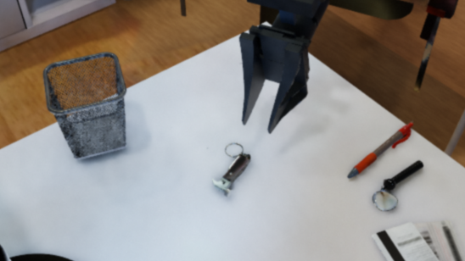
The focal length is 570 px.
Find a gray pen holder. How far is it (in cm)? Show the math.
Location: (105, 142)
Edge pixels: (78, 57), (97, 155)
Span in pixels = sqrt((97 - 78)^2 + (155 - 57)^2) = 100 px
True span: about 13.7 cm
Depth = focal length * true span / span in pixels = 570 * 13.7 / 100 = 78.1 cm
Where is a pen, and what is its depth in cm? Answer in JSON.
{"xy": [358, 164], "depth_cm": 76.5}
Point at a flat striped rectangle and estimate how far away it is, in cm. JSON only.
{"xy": [403, 238], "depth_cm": 68.8}
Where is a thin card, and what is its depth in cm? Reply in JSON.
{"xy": [447, 233], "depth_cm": 69.6}
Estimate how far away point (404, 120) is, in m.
1.85
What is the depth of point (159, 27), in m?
2.22
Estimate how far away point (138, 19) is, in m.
2.26
